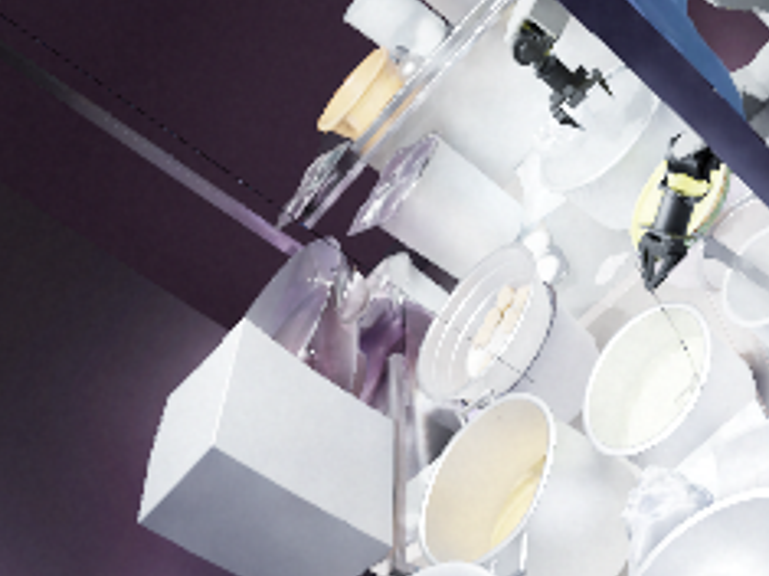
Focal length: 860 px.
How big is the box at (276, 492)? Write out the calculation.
Physical size ≈ 39.8 cm
Endpoints: (235, 572), (333, 383)
Size in the image = √((333 - 235)² + (572 - 383)²) = 213 px
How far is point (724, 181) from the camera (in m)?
1.456
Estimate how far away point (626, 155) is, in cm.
171.7
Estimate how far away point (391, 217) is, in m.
2.128
